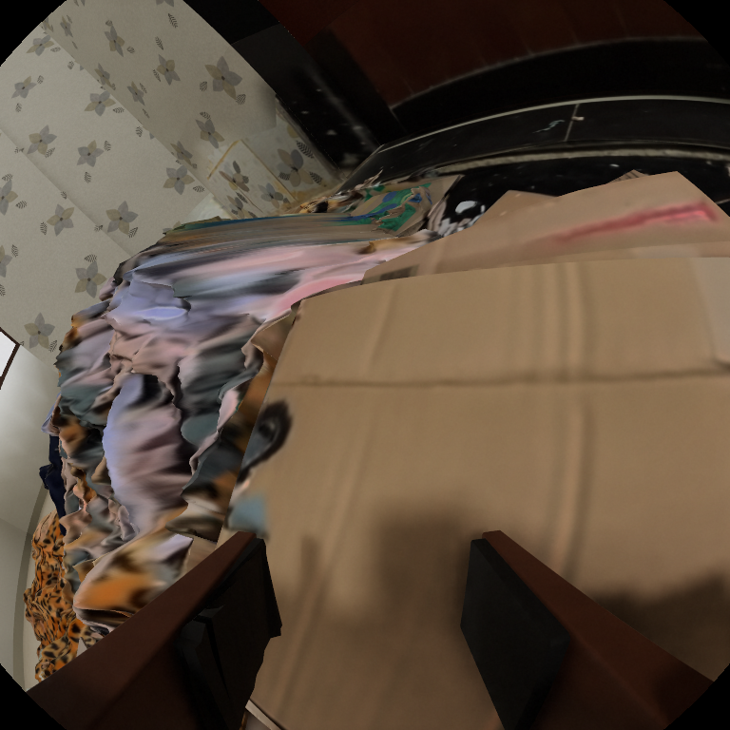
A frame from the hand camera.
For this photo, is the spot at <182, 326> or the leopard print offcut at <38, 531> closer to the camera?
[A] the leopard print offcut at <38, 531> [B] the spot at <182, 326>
B
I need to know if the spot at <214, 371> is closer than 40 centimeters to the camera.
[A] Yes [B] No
A
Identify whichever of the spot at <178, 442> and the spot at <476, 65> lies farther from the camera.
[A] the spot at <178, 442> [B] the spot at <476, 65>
B
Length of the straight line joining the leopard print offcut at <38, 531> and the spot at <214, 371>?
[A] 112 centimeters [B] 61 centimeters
B
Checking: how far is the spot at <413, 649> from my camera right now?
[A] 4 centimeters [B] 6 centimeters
B
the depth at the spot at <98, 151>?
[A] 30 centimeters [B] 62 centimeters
B
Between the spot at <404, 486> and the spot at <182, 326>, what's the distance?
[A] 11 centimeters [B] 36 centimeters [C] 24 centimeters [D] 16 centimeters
D
